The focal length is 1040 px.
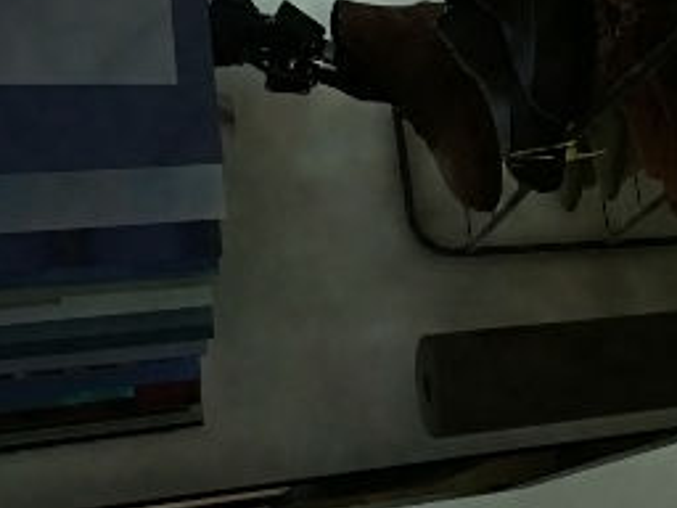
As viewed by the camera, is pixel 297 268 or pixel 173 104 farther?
pixel 297 268

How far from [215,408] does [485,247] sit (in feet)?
1.316

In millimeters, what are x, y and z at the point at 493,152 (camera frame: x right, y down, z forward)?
(175, -116, 1177)

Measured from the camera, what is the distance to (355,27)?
122.3 centimetres

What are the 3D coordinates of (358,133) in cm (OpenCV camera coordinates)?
(2.9, -16.2, 143.1)

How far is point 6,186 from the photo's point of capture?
54.1cm

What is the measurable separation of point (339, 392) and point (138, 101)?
90.1cm

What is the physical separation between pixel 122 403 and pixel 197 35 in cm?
63.9

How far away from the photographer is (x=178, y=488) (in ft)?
4.194

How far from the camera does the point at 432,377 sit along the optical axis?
122.9 centimetres

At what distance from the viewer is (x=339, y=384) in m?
1.336

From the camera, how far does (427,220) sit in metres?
1.411

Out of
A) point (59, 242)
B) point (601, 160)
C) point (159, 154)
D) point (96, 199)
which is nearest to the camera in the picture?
point (159, 154)

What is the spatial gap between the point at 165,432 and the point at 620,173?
0.625 metres

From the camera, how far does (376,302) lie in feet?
4.498

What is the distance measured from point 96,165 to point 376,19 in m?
0.815

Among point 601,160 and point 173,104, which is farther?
point 601,160

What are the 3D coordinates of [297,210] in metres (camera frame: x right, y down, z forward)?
(-0.049, -0.056, 1.390)

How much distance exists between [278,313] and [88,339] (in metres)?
0.561

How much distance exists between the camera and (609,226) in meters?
1.447

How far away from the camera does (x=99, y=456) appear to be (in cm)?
127.7

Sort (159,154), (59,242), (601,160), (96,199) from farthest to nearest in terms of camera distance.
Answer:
(601,160)
(59,242)
(96,199)
(159,154)

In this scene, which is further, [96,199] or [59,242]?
[59,242]
